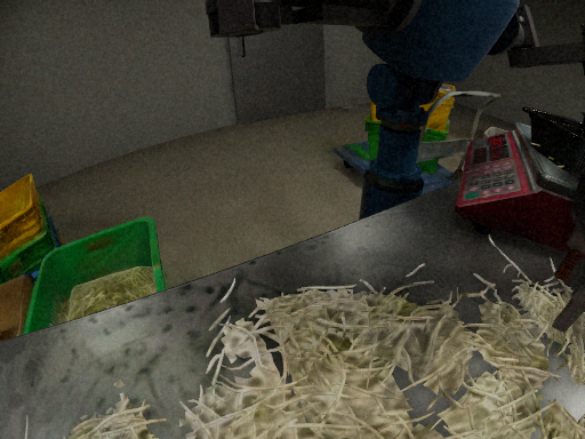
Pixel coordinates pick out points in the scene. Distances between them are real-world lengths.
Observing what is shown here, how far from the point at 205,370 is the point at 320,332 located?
100 mm

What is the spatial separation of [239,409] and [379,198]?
1.897 feet

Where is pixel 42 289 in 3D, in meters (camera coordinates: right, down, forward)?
(-0.716, 0.202, 0.574)

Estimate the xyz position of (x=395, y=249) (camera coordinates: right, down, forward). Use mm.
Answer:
(116, 34, 304)

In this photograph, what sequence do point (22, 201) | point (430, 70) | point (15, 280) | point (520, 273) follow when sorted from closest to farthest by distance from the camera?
point (520, 273) → point (430, 70) → point (15, 280) → point (22, 201)

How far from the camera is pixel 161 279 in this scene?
0.592 metres

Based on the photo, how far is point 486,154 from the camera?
0.393 m

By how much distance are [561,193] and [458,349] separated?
211 millimetres

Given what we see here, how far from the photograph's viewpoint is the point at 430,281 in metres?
0.251

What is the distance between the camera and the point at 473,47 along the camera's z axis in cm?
37.3

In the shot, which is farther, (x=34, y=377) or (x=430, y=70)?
(x=430, y=70)

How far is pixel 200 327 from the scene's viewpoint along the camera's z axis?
233 mm

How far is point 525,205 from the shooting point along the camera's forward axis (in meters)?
0.247

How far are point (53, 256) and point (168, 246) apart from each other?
0.854 m

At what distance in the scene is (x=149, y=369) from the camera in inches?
7.67

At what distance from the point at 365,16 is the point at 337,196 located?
160.4 centimetres

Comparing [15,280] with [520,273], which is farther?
[15,280]

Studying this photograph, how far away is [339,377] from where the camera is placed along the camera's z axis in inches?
7.34

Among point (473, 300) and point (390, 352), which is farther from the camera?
point (473, 300)

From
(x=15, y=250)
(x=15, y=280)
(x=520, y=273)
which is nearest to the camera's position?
(x=520, y=273)

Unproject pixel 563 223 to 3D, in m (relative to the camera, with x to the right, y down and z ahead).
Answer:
(0.313, 0.005, 0.221)

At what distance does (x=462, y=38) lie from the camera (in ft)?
1.130

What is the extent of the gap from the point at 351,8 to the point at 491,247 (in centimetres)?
34.5
